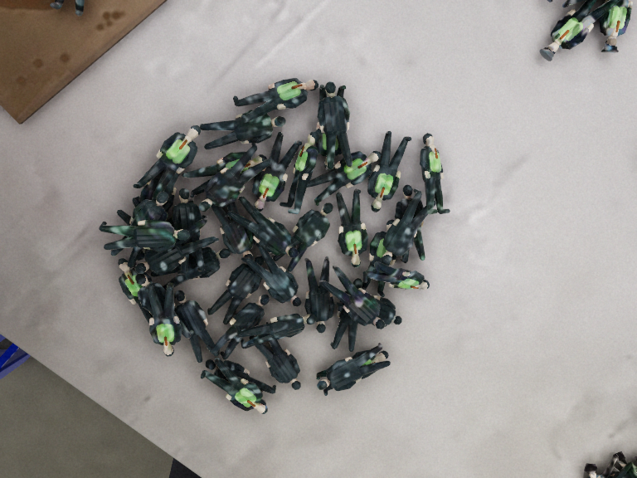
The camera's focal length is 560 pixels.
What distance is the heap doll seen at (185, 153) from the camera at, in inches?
It's about 8.7 in away.
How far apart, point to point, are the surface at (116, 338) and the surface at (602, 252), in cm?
Best guess: 22.7 cm.
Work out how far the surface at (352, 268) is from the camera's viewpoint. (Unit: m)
About 0.251 m from the camera.
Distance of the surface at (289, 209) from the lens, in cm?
The depth is 23.1 cm.
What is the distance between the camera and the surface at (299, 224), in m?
That's 0.238 m.
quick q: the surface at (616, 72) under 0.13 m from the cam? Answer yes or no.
No
